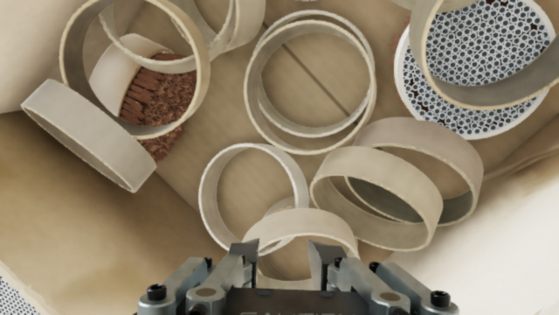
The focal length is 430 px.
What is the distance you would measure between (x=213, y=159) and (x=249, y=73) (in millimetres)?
86

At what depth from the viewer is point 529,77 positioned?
0.243m

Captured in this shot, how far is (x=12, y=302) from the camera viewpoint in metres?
0.411

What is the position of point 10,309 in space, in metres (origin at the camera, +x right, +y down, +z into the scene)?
(-0.263, 0.149, 0.417)

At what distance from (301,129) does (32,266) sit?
204mm

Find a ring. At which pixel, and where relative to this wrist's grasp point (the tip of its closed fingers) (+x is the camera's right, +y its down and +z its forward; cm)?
[534, 85], offset (14.0, -8.8, 0.6)

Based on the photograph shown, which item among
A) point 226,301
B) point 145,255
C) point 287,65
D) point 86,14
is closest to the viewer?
point 226,301

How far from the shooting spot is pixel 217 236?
0.353 m

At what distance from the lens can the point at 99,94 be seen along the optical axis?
0.946 ft

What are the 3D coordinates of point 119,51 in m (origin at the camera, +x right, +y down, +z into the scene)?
(-0.111, -0.073, 0.294)

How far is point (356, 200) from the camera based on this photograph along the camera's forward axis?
35.8 cm

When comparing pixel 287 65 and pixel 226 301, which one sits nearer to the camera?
pixel 226 301

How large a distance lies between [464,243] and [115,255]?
0.762 ft

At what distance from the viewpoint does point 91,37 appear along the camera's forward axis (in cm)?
32.5

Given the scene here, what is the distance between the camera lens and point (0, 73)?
0.892 feet

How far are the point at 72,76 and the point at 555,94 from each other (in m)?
0.329

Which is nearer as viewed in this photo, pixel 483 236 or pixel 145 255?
pixel 483 236

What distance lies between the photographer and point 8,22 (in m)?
0.245
